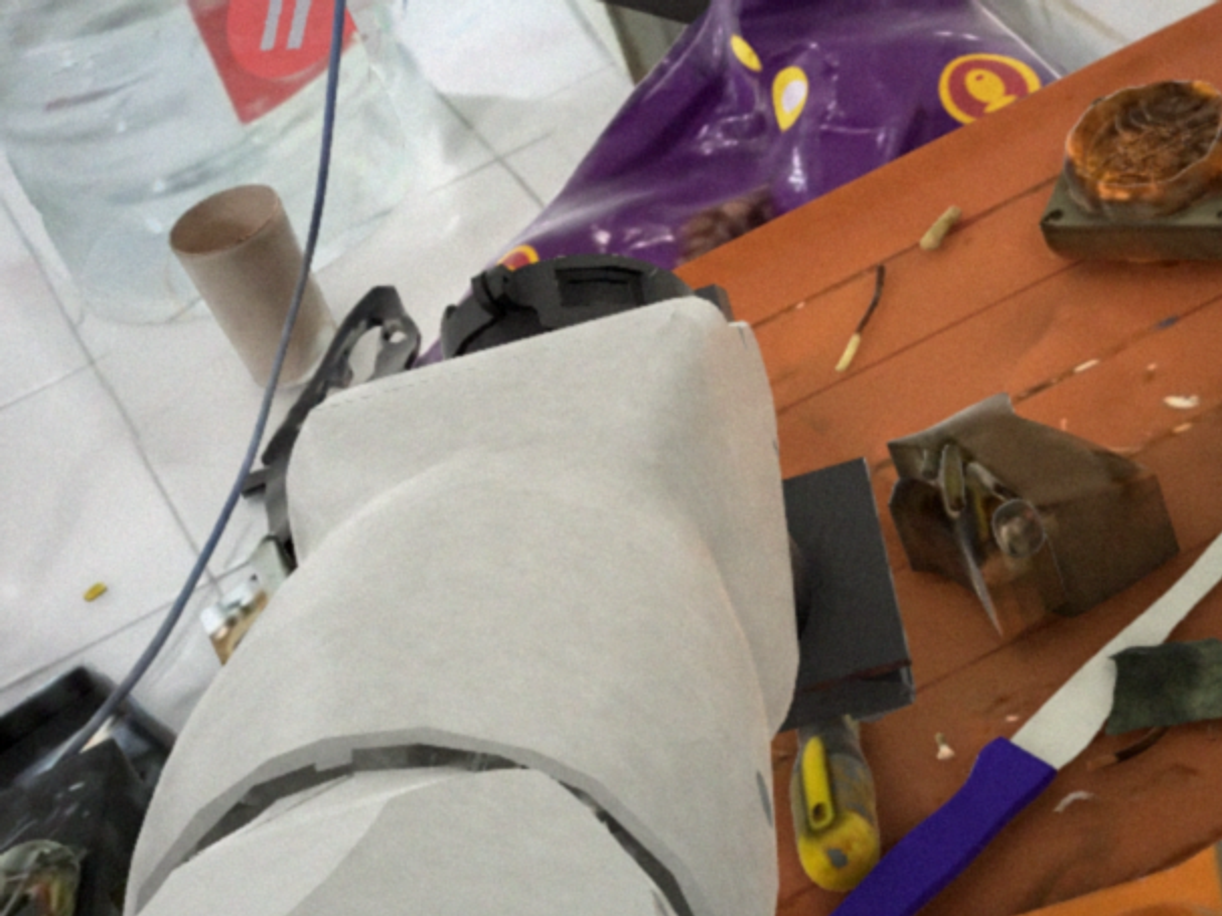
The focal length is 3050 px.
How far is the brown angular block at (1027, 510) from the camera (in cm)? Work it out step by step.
Physical size: about 8.2 cm
Opposite edges: (980, 401), (1075, 617)
Apparent size = sqrt((1075 - 980)^2 + (617 - 401)^2) = 236 px
Distance = focal length * physical size / apparent size = 3050 * 8.2 / 236 = 106.0 cm
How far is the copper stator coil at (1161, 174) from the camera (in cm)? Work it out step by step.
Physical size: about 7.5 cm
Opposite edges: (1154, 265), (1169, 80)
Apparent size = sqrt((1169 - 1154)^2 + (265 - 80)^2) = 186 px
Distance = focal length * physical size / apparent size = 3050 * 7.5 / 186 = 123.0 cm
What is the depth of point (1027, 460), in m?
1.019
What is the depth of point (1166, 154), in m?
1.162
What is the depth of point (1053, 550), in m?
1.016
